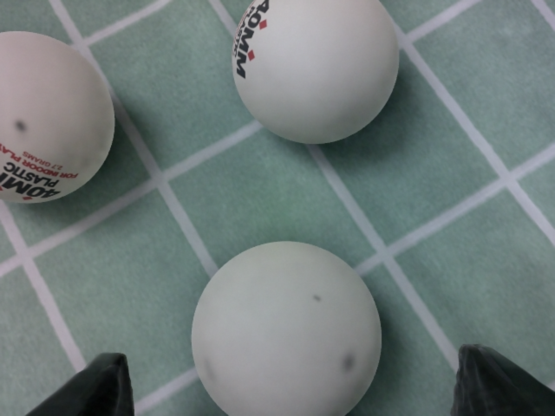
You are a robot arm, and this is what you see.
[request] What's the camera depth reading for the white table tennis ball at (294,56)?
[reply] 12.5 cm
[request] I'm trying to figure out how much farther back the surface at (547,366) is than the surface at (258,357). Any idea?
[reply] 3.5 cm
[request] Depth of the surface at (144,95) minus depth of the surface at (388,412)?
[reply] 2.3 cm
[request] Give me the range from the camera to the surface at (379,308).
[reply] 14.7 cm
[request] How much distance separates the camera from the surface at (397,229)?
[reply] 15.2 cm
